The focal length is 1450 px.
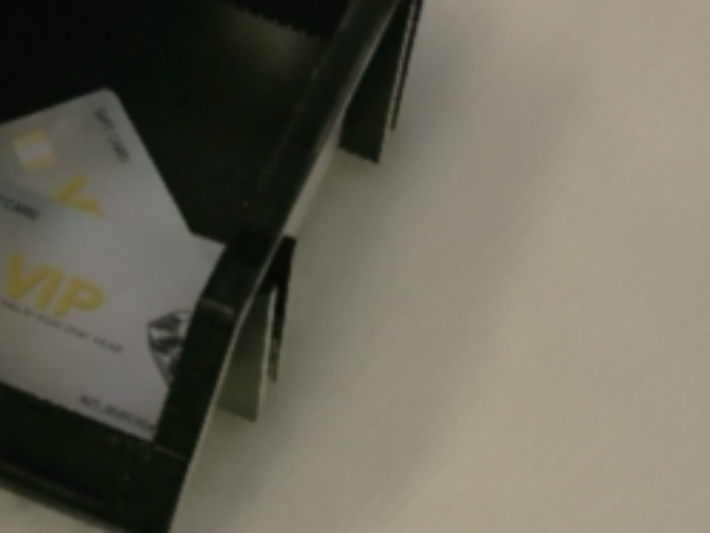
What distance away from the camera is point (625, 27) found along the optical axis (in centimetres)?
46.1

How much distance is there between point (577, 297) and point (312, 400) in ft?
0.273

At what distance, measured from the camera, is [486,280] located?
1.353 ft

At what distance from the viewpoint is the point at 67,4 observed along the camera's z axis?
0.440m

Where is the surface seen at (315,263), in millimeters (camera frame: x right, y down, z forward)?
(-11, -1, 410)

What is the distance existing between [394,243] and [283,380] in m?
0.054

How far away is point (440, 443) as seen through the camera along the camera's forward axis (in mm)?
388

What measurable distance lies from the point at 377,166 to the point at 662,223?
0.087 meters

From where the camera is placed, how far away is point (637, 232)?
425 millimetres

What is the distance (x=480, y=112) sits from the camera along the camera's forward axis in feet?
1.444

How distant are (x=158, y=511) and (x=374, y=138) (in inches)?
5.28

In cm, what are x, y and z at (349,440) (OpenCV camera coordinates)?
(-0.1, 4.6, 38.6)

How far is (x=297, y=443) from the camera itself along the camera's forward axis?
38.4 centimetres

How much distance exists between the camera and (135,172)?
41.2 cm
